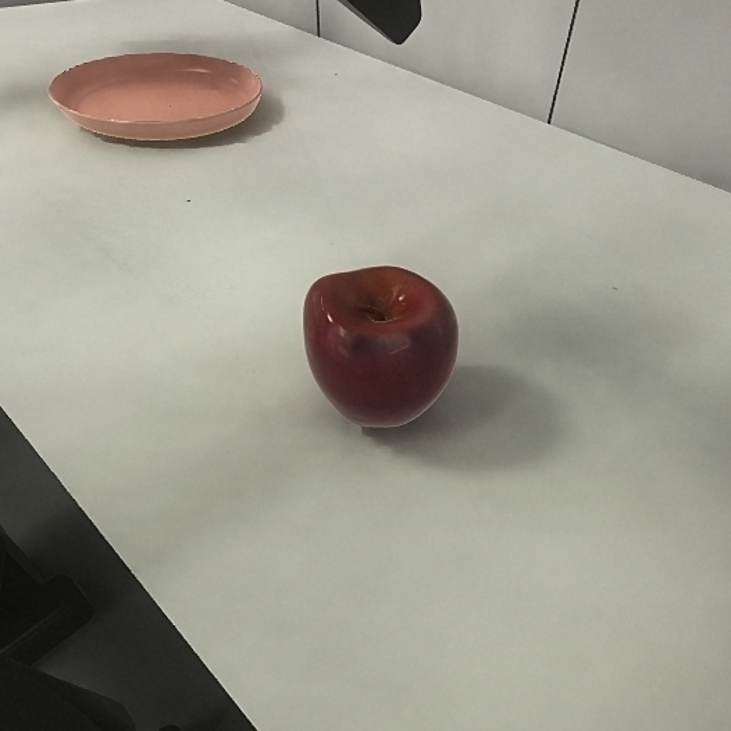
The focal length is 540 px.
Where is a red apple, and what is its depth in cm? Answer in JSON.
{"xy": [363, 353], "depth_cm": 23.1}
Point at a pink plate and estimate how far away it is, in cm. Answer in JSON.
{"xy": [154, 93], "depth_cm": 59.1}
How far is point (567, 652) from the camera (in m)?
0.224
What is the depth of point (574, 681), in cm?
21.7
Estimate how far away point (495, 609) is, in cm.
23.4
